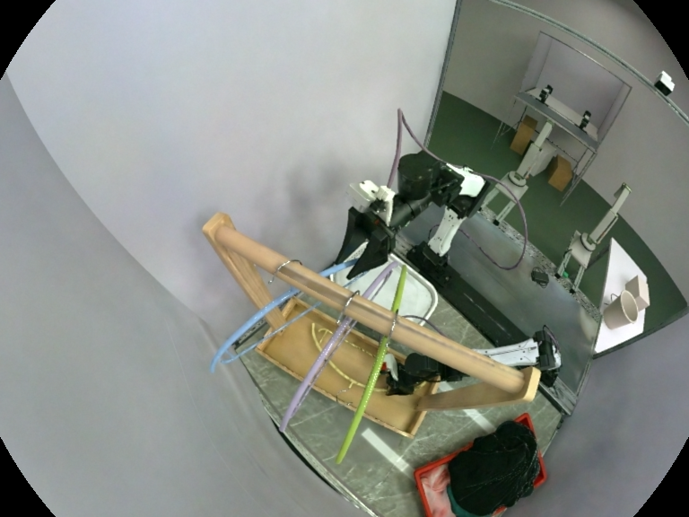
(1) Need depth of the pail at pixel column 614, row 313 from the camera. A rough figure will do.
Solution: ~35 in
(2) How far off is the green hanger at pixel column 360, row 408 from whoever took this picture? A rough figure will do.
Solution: ~13 in
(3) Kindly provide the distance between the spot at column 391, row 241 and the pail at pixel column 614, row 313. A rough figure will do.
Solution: ~59 in
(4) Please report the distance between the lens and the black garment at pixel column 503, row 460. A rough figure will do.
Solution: ~19 in
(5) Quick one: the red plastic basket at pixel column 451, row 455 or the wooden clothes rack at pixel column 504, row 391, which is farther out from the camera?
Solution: The red plastic basket
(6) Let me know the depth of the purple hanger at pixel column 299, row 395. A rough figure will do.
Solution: ~14 in
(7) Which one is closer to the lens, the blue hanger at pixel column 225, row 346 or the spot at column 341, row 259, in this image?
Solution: The blue hanger at pixel column 225, row 346
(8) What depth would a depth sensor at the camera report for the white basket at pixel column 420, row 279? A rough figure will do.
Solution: ~35 in
